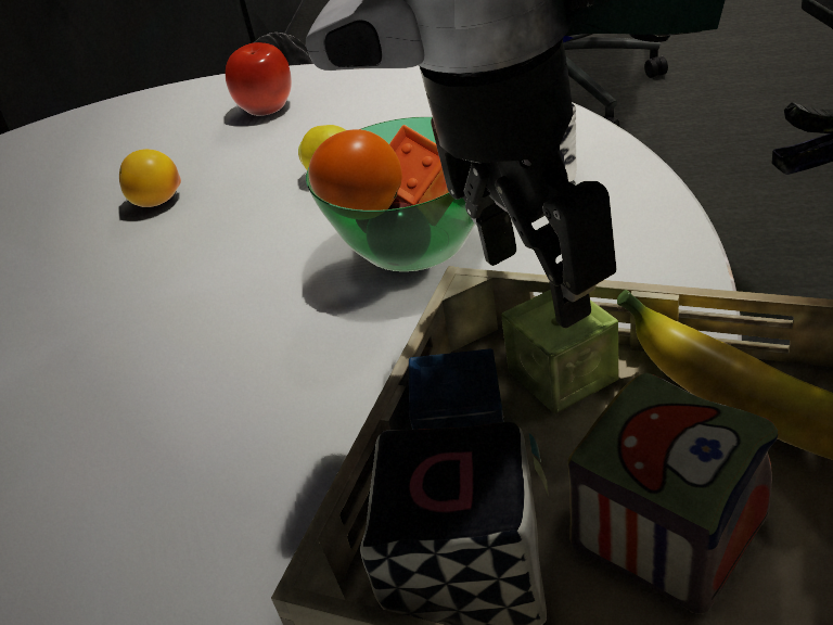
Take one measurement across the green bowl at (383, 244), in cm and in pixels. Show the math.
Physical size ≈ 11.7 cm
Edge pixels: (323, 214), (466, 239)
Size in the image = sqrt((466 - 323)^2 + (239 - 214)^2) = 145 px
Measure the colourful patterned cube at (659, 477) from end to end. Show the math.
Physical size ≈ 10.5 cm
Edge pixels: (584, 437), (758, 530)
Size in the image = sqrt((758 - 584)^2 + (530 - 437)^2) = 197 px
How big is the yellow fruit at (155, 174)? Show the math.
Physical size ≈ 5.8 cm
Edge pixels: (120, 186), (176, 168)
Size in the image = sqrt((176 - 120)^2 + (186 - 168)^2) = 59 px
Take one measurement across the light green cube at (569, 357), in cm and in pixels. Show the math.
Physical size ≈ 7.4 cm
Edge pixels: (535, 296), (590, 394)
Size in the image = sqrt((590 - 535)^2 + (394 - 296)^2) = 112 px
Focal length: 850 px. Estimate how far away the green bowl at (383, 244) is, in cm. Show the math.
Distance from the camera = focal length * physical size / size in the image = 850 * 11.7 / 145 = 68.6 cm
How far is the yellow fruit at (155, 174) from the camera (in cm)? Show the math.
Distance from the camera = focal length * physical size / size in the image = 850 * 5.8 / 59 = 83.6 cm
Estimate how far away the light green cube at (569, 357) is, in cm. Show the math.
Distance from the camera = focal length * physical size / size in the image = 850 * 7.4 / 112 = 56.2 cm
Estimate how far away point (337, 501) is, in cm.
46.7
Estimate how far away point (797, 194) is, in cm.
201.8
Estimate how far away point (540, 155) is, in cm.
44.0
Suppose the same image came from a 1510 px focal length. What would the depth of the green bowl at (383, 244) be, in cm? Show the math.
Distance from the camera = focal length * physical size / size in the image = 1510 * 11.7 / 145 = 121.8 cm
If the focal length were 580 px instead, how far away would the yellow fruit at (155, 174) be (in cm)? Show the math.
Distance from the camera = focal length * physical size / size in the image = 580 * 5.8 / 59 = 57.0 cm
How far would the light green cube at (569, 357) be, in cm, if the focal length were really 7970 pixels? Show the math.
Distance from the camera = focal length * physical size / size in the image = 7970 * 7.4 / 112 = 526.6 cm
